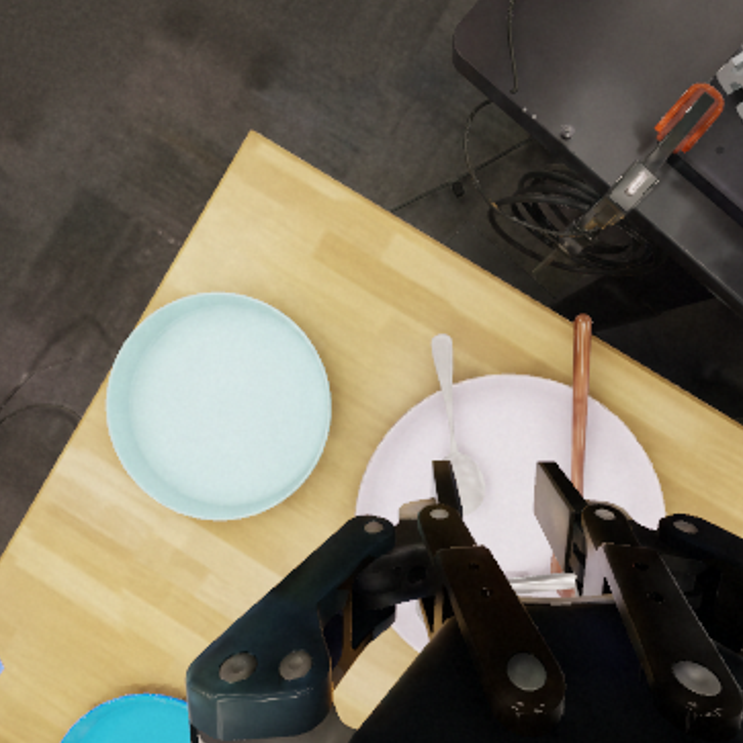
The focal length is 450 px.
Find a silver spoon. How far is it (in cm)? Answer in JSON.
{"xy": [467, 488], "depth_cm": 37.4}
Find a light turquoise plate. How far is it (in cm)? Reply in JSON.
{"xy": [203, 404], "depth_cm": 38.4}
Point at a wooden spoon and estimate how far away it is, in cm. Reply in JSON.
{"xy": [580, 371], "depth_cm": 34.1}
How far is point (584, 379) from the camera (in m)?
0.342
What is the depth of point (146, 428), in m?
0.387
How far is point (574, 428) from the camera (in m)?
0.350
